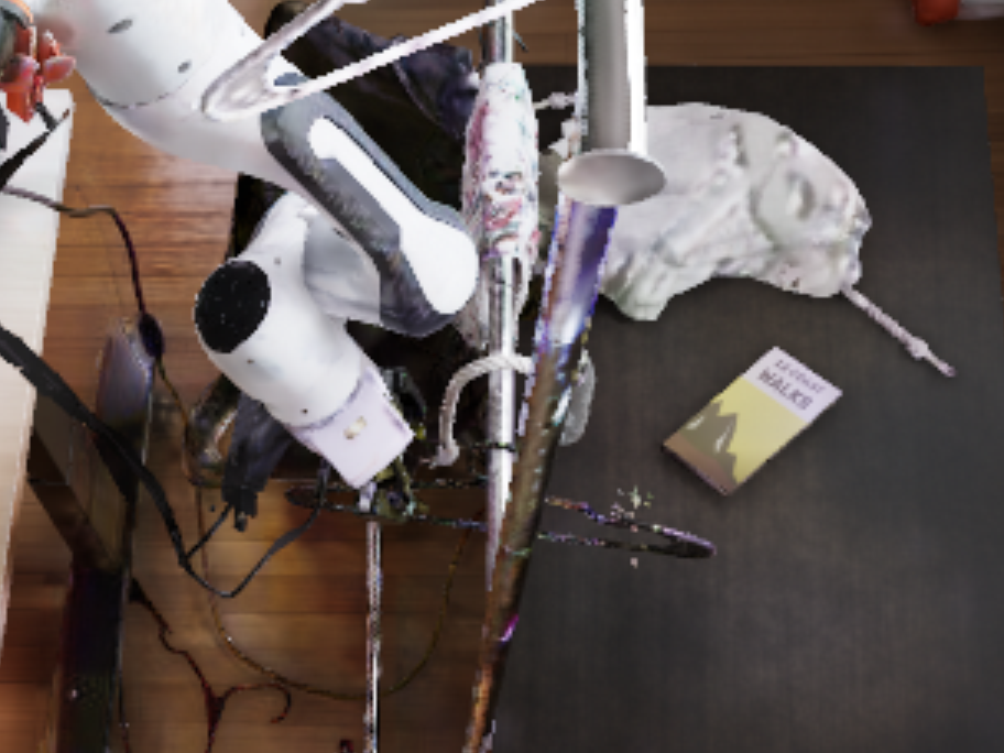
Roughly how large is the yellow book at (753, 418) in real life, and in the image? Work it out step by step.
Real size ≈ 17.8 cm
Endpoints: (693, 471), (809, 370)
Size in the image = √((809 − 693)² + (471 − 370)²) = 154 px
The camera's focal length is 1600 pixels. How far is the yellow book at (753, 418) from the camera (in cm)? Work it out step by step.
Depth = focal length × real size / size in the image = 1600 × 17.8 / 154 = 184.9 cm
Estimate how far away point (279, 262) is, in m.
1.208
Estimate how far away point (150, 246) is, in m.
2.455
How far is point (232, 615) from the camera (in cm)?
223.6
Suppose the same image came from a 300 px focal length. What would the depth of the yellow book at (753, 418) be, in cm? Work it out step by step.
Depth = focal length × real size / size in the image = 300 × 17.8 / 154 = 34.7 cm
